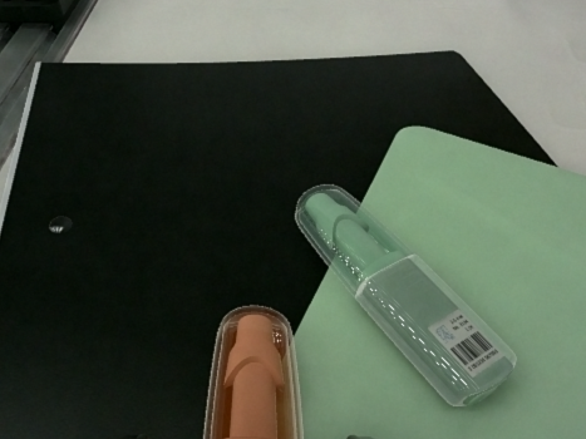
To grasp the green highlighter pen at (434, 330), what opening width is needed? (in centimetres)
2.5
